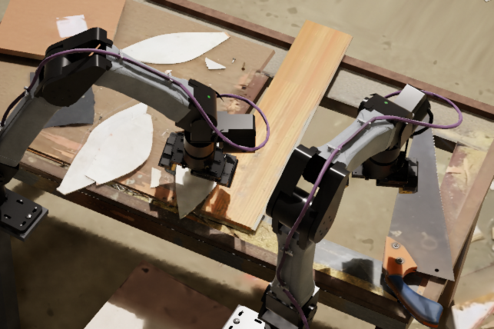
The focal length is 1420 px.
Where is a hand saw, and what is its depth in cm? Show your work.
Pixel: (419, 244)
Opposite edges: (388, 233), (446, 226)
Size in the image = sqrt((446 - 388)^2 + (233 - 226)^2) = 58 px
Actual size: about 11.1 cm
Depth = focal length * actual size / size in the image = 1420 * 11.1 / 58 = 271.8 cm
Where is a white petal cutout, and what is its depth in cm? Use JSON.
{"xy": [154, 53], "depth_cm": 293.3}
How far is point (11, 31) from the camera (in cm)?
292.4
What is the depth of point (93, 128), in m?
2.81
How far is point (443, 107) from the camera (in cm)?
288.1
